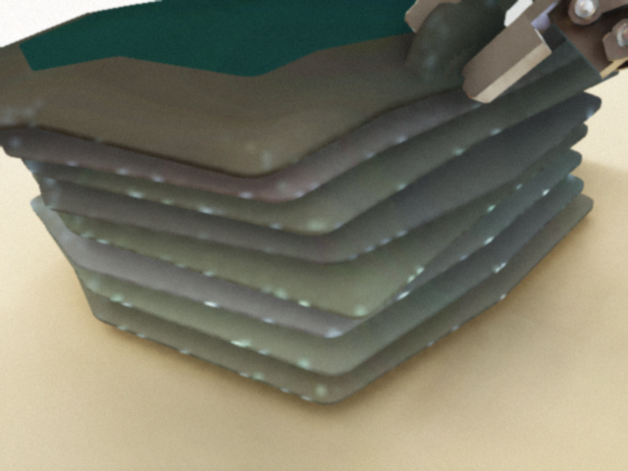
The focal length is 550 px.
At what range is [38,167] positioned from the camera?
0.17 metres

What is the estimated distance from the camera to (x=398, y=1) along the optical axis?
0.16 m

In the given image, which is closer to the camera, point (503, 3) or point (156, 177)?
point (156, 177)

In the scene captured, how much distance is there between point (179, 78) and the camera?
0.12 metres

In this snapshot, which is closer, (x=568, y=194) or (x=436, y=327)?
(x=436, y=327)

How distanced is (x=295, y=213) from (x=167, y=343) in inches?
3.24

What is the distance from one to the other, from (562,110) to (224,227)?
0.12 meters

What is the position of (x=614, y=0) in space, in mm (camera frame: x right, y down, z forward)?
(61, -48, 111)

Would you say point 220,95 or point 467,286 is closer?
point 220,95

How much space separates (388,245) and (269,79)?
55 mm

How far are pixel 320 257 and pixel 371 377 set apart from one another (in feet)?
0.16

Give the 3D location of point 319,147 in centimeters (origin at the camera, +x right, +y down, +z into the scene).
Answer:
(0.1, -1.7, 10.9)

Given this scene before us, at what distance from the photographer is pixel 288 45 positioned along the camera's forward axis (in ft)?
0.42

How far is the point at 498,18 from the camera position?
13.1 cm

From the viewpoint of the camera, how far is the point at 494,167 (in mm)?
155

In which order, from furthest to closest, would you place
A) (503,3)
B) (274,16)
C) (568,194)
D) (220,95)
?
1. (568,194)
2. (503,3)
3. (274,16)
4. (220,95)

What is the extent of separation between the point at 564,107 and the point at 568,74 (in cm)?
1.1

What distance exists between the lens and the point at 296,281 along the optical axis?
0.14 metres

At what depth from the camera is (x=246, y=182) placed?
0.12m

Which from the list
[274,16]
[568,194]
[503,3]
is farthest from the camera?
[568,194]

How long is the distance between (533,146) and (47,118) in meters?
0.13

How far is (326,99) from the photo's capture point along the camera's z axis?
0.11 m

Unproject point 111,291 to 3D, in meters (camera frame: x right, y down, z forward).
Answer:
(-0.069, 0.019, 0.187)
